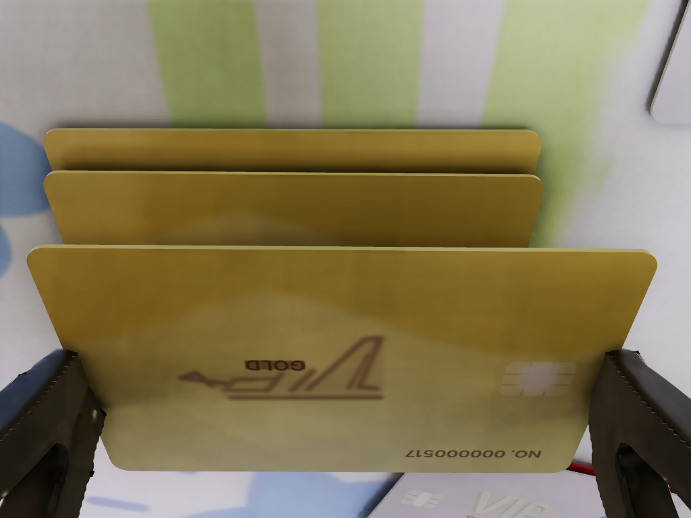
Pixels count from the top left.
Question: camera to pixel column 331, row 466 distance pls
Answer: 11.5 centimeters or so.

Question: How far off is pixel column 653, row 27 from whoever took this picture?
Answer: 9.6 centimeters, roughly.

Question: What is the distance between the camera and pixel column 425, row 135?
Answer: Roughly 10.5 centimeters.

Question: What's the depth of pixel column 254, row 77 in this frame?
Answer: It's roughly 10.0 centimeters from the lens.

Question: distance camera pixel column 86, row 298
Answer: Close to 8.7 centimeters.

